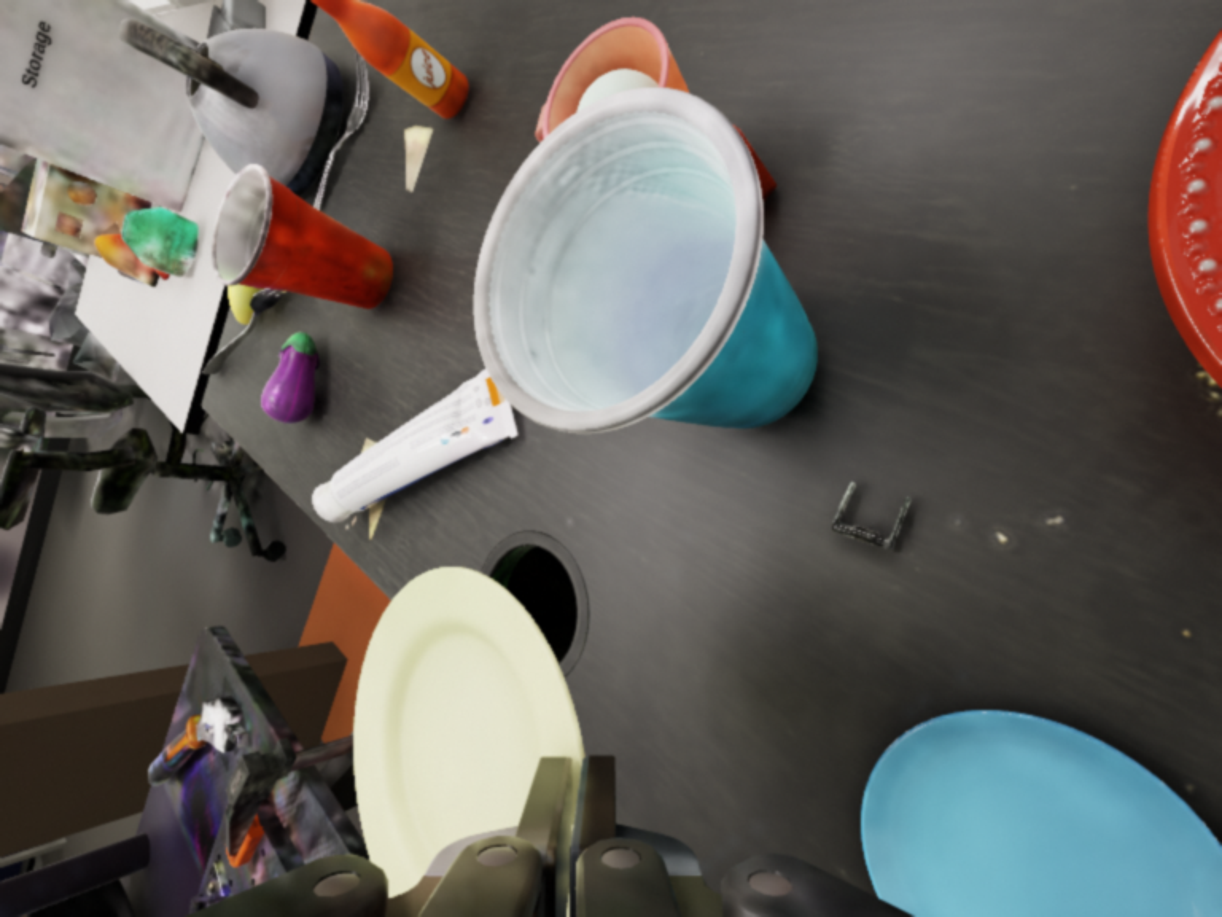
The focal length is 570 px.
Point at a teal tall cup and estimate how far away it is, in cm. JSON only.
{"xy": [661, 317], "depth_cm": 25.8}
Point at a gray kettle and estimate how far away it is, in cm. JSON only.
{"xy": [253, 118], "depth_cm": 47.7}
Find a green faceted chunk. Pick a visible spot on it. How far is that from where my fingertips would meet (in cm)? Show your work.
Where the fingertips would meet: at (577, 808), depth ≈ 11.8 cm
Green faceted chunk: at (143, 230), depth ≈ 85.3 cm
Forward = object depth - fingertip depth = 85.3 - 11.8 = 73.5 cm
Right of the fingertips ≈ -69.0 cm
Down from the fingertips ≈ -41.3 cm
Straight-line distance = sqrt(forward^2 + right^2 + down^2) = sqrt(73.5^2 + (-69.0)^2 + (-41.3)^2) = 108.9 cm
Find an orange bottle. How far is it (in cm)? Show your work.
Location: (390, 58)
Edge pixels: (387, 77), (419, 37)
Size in the image = sqrt((419 - 387)^2 + (77 - 37)^2) = 51 px
Physical size ≈ 3.3 cm
Distance from the camera = focal length * physical size / size in the image = 570 * 3.3 / 51 = 36.9 cm
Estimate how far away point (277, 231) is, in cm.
35.9
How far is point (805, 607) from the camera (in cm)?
23.8
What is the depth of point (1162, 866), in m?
0.17
